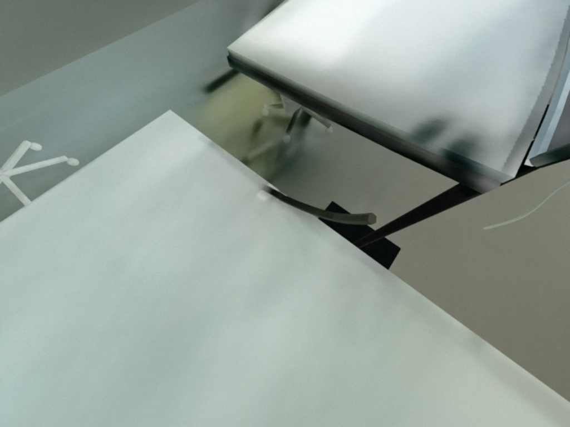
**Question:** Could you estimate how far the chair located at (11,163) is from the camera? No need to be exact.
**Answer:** around 104cm

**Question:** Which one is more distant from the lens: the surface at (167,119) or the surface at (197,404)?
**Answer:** the surface at (167,119)

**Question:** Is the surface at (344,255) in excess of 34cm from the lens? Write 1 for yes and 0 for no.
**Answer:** 0

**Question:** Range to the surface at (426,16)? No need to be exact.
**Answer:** around 16cm

